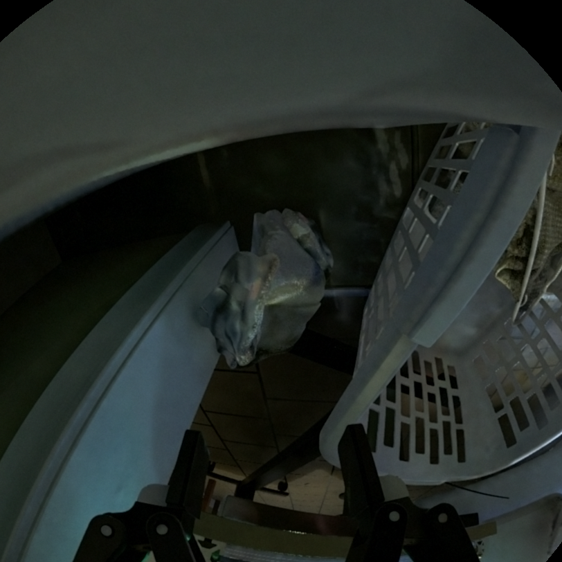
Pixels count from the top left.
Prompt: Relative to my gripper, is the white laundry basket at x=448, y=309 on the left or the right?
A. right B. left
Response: A

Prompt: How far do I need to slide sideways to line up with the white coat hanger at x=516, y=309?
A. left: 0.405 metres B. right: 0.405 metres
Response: B

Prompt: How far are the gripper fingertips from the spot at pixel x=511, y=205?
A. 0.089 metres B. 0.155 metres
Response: B

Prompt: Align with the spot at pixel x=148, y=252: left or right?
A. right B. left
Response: B

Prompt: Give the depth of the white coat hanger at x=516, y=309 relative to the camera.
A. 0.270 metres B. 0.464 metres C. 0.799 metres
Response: A

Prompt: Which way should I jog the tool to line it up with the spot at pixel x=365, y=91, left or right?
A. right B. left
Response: A

